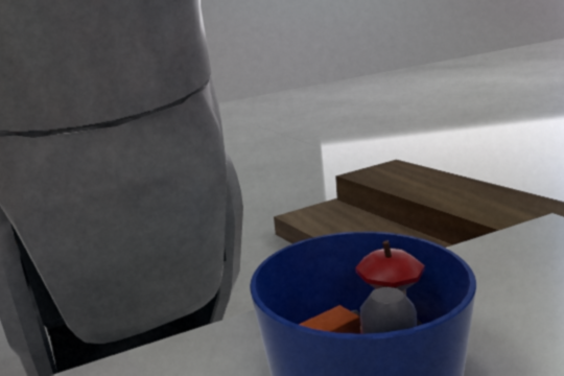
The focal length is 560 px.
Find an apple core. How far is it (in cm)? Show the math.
Position in the image: (388, 264)
Edge pixels: (368, 253), (411, 285)
Size in the image = √((411 − 368)² + (285 − 253)²) = 54 px
Actual size ≈ 3.2 cm
Depth = focal length × actual size / size in the image = 560 × 3.2 / 54 = 33.2 cm
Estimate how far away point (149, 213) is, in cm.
43.1
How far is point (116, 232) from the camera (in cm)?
42.5
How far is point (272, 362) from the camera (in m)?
0.316
